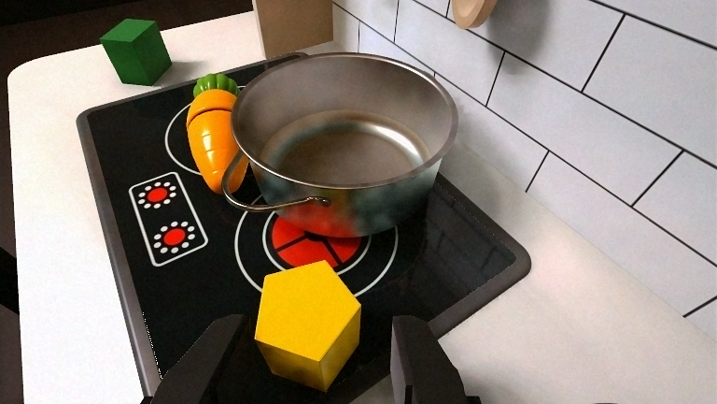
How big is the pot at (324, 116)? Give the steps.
Physical size ≈ 11.3 cm
Opposite edges: (232, 106), (436, 173)
Size in the image = √((436 - 232)² + (173 - 106)²) = 215 px
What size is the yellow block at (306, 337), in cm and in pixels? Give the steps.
Physical size ≈ 5.1 cm
Opposite edges: (299, 383), (320, 260)
Size in the image = √((320 - 299)² + (383 - 260)²) = 125 px
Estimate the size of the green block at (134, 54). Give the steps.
Physical size ≈ 4.6 cm
Opposite edges: (113, 66), (163, 39)
Size in the image = √((163 - 113)² + (66 - 39)²) = 57 px
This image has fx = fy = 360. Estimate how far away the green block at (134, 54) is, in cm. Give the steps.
Distance = focal length × physical size / size in the image = 360 × 4.6 / 57 = 29.1 cm
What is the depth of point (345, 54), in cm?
23.3
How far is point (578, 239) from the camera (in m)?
0.209
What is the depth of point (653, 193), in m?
0.169
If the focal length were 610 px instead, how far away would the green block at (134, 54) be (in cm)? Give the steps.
Distance = focal length × physical size / size in the image = 610 × 4.6 / 57 = 49.2 cm
